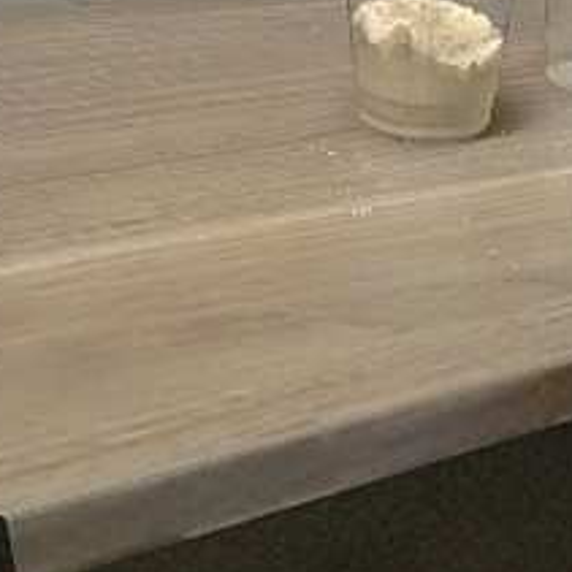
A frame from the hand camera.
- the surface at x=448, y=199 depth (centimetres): 34.7
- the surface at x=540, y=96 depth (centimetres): 44.5
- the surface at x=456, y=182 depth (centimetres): 36.0
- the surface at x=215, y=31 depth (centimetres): 54.1
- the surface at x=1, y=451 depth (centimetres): 23.6
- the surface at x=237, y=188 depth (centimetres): 35.9
